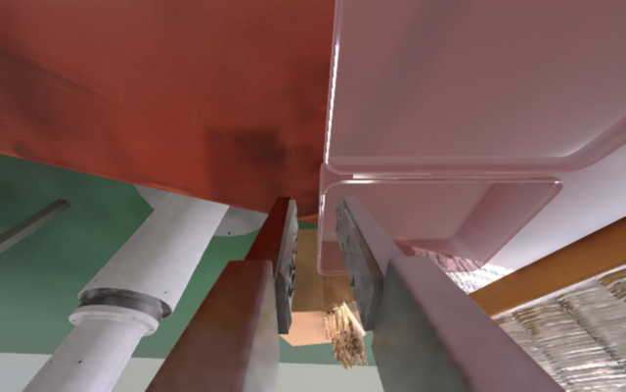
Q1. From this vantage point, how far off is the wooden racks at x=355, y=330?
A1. 99.1 cm

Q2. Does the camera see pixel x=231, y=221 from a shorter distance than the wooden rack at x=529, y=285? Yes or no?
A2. no

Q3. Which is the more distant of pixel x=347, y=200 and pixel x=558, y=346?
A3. pixel x=558, y=346

